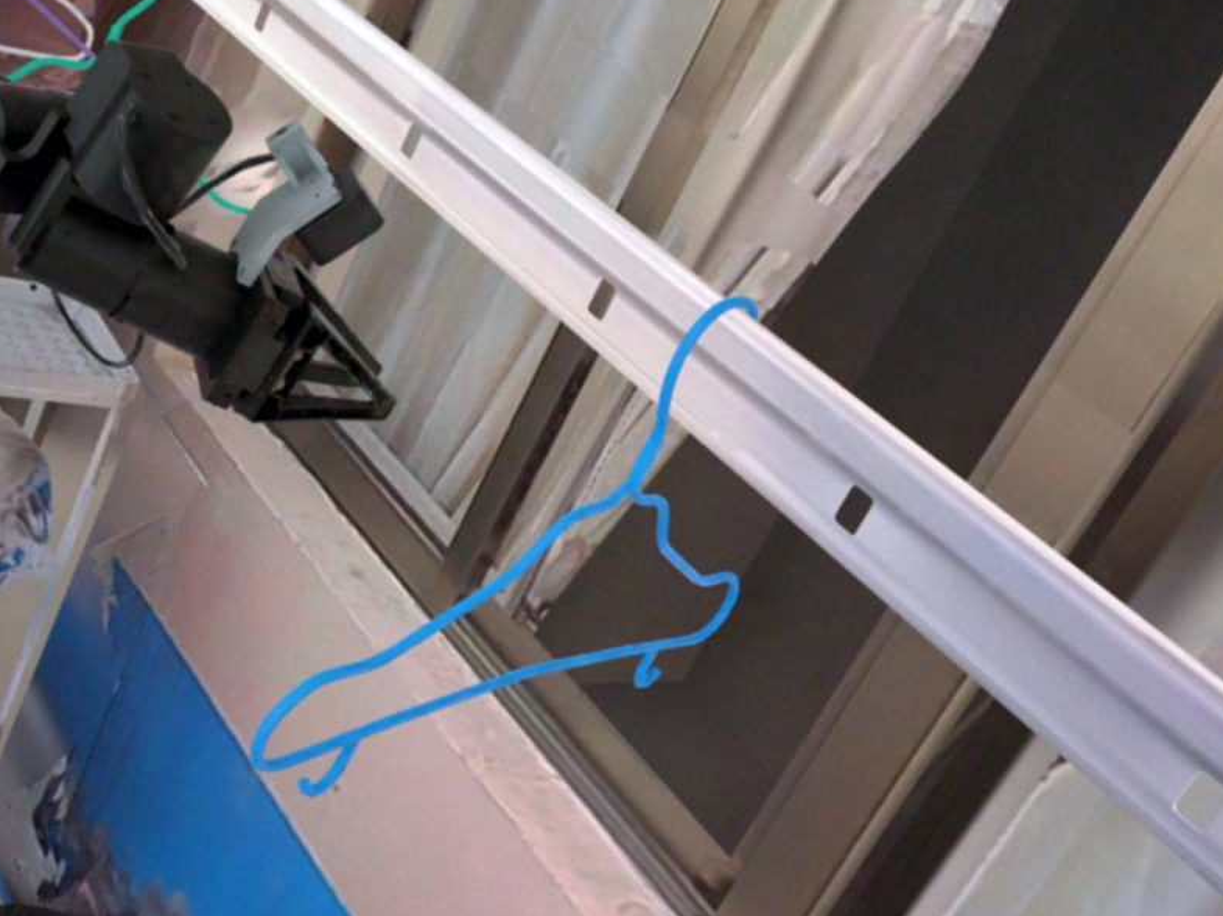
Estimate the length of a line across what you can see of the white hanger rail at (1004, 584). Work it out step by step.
Real size ≈ 6.3 cm
Opposite edges: (944, 654), (1042, 542)
Apparent size = √((1042 − 944)² + (654 − 542)²) = 149 px
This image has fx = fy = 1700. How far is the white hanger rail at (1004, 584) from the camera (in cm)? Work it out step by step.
Distance = focal length × real size / apparent size = 1700 × 6.3 / 149 = 71.9 cm
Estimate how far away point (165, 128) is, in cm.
78.6
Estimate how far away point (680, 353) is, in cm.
78.2
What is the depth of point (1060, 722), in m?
0.666
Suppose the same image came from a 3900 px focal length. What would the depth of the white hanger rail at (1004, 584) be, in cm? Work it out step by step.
Distance = focal length × real size / apparent size = 3900 × 6.3 / 149 = 164.9 cm
